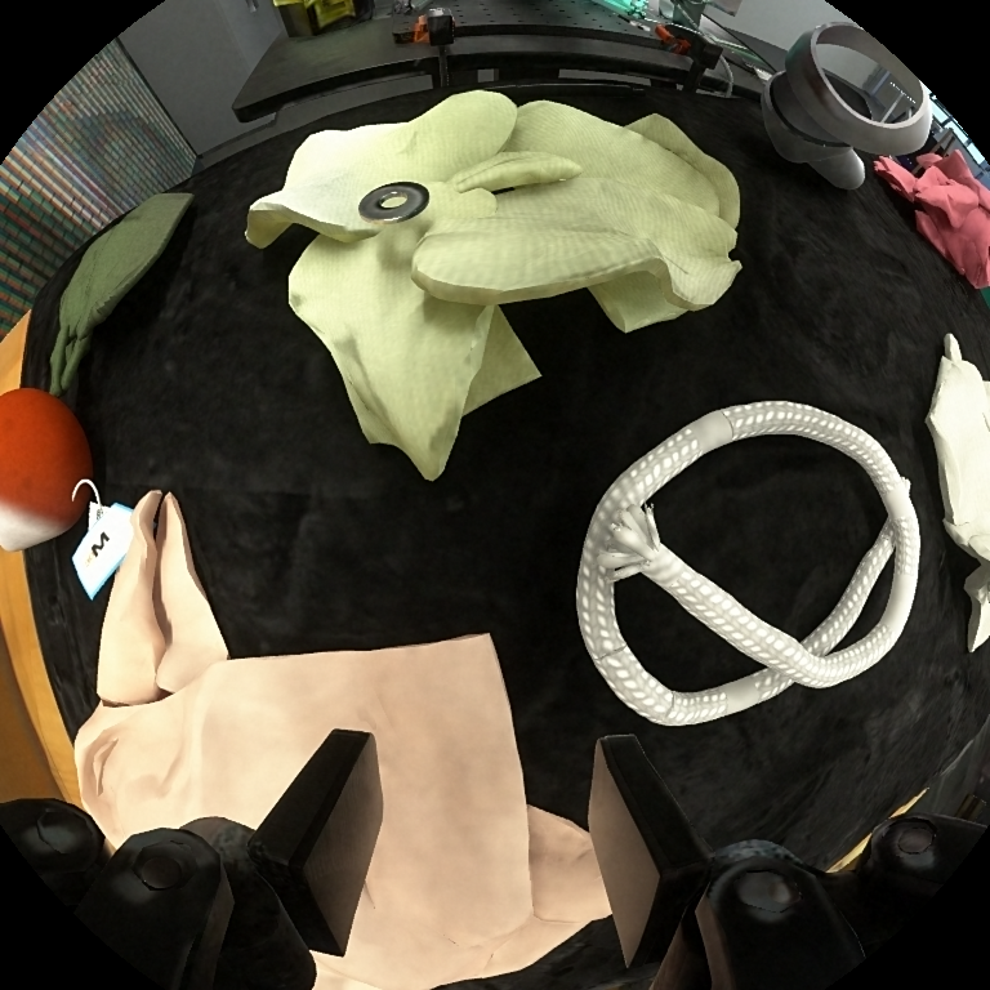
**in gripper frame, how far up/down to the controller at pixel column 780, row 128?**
Up by 28.5 centimetres.

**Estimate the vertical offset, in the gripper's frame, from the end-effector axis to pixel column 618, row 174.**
Up by 19.9 centimetres.

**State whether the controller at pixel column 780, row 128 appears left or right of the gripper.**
Right.

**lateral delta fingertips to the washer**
Left by 2.8 centimetres.

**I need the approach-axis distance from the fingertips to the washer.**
1.5 centimetres.

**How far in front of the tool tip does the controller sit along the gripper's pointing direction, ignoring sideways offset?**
4.1 centimetres.

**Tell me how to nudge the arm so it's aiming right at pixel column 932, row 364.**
Right by 31.9 centimetres; up by 15.7 centimetres.

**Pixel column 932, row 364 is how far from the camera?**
16.2 centimetres.

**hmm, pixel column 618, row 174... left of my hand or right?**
Right.

